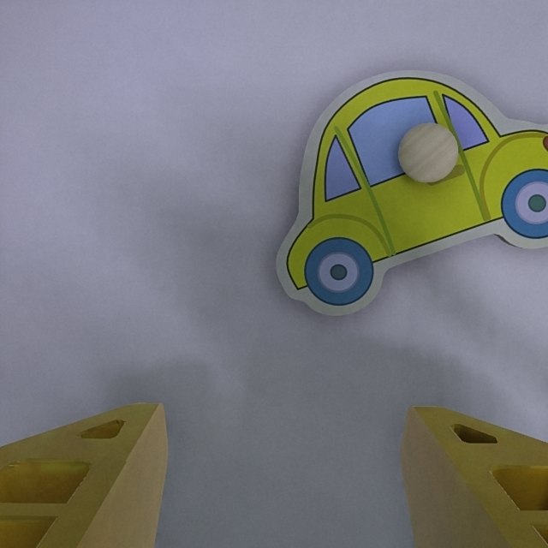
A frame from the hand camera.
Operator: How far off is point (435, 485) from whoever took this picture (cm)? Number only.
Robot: 8.4
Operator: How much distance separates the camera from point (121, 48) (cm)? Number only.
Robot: 13.7
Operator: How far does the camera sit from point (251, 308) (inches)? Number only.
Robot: 5.6
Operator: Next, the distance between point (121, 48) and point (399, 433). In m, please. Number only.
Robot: 0.115
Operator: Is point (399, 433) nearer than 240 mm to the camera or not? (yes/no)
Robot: Yes.
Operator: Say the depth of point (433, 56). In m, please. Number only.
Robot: 0.135
